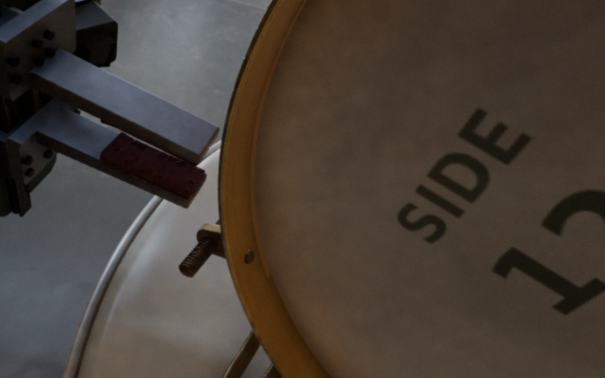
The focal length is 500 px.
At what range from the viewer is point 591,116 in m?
0.100

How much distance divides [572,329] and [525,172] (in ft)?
0.179

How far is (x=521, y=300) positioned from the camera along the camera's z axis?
141mm

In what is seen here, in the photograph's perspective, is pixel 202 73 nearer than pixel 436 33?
No

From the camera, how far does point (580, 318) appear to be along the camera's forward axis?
0.444ft

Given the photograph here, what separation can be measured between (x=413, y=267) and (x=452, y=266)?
1.3 cm

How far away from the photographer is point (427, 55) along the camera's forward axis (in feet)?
0.356

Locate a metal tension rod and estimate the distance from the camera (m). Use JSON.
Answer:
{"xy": [200, 253], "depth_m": 0.177}

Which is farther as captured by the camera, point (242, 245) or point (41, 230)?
point (41, 230)

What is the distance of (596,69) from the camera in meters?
0.094

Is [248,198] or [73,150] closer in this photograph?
[248,198]

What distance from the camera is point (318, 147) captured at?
141 mm

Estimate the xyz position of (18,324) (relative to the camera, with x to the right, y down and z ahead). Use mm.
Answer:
(-391, 186, 711)

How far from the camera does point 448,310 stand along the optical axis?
0.521ft

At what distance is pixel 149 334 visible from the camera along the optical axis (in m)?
0.252

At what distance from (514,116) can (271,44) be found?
0.057 m

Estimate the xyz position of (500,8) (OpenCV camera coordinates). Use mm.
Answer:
(39, -35, 95)

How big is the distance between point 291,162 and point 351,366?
102 mm
